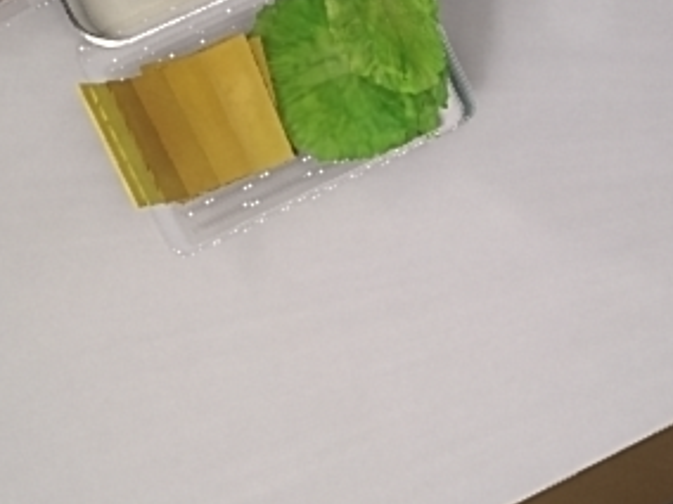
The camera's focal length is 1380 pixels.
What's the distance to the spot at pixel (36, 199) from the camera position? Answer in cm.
I'd estimate 88.0 centimeters.

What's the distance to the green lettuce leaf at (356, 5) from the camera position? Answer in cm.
I'd estimate 83.2 centimeters.

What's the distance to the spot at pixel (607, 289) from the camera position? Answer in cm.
I'd estimate 87.9 centimeters.

